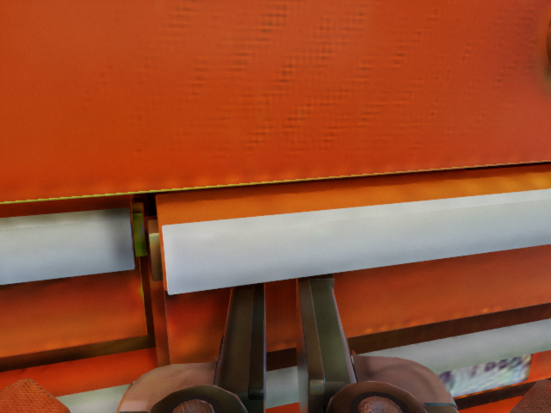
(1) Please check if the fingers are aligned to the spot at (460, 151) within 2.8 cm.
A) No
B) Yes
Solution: A
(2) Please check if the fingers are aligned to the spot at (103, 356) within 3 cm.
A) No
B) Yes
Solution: A
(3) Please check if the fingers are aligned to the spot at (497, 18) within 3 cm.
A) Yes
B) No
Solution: B
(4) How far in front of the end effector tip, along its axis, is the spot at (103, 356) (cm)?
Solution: 0.8 cm
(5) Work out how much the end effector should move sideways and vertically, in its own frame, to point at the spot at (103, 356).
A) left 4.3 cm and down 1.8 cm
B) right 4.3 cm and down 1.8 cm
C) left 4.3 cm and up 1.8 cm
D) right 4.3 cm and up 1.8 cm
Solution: A
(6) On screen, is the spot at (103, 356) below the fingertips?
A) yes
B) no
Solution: A
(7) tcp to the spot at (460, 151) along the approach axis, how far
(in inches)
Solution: 0.2 in
